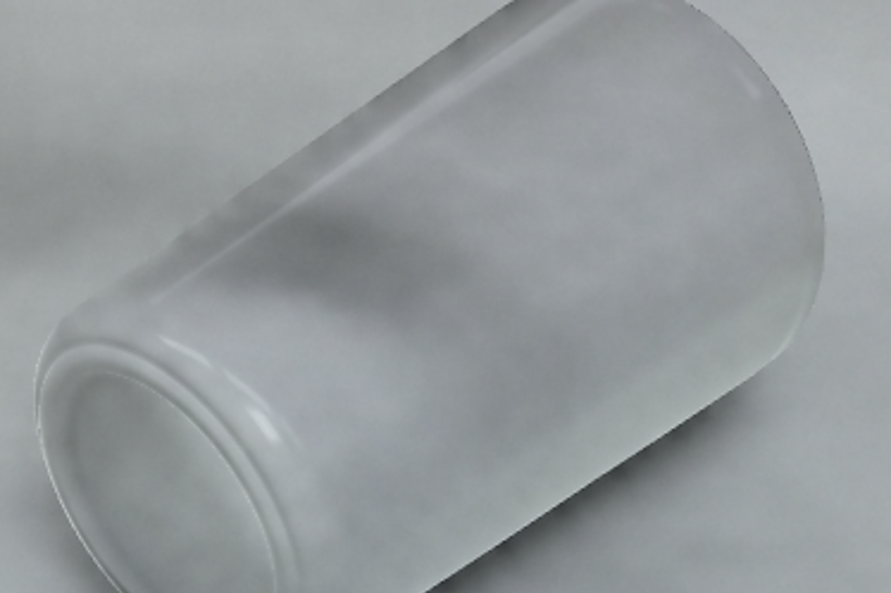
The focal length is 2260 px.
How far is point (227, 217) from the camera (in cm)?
36.8
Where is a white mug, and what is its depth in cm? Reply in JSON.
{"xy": [453, 325], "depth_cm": 35.8}
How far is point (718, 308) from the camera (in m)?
0.396
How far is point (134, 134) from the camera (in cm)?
56.9
